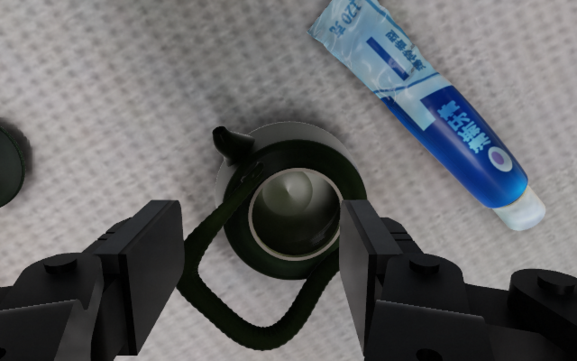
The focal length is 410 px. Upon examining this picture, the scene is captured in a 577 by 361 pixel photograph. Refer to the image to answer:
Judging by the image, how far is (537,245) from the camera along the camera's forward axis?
32.4 cm

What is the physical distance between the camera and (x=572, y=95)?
0.977 ft

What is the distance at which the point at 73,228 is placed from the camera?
0.28 m

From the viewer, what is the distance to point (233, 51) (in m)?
0.27

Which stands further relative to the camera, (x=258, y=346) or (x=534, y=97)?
(x=534, y=97)

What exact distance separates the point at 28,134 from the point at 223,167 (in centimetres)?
12.7

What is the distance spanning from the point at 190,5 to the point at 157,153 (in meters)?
0.10

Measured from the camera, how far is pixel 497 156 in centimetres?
26.8

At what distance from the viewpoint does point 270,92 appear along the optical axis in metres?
0.27

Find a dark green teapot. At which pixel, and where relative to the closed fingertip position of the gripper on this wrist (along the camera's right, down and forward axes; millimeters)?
(306, 185), offset (20, -13, 178)

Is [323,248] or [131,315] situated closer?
[131,315]

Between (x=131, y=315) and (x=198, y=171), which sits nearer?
(x=131, y=315)

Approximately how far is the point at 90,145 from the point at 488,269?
30.7 cm

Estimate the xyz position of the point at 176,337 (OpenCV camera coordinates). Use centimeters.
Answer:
(-8.4, 11.8, 30.9)

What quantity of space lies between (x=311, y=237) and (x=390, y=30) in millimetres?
149

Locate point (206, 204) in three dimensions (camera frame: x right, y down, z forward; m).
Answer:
(-0.058, 0.017, 0.288)

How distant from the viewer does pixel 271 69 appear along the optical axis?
0.889 ft

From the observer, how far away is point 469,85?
28.8cm
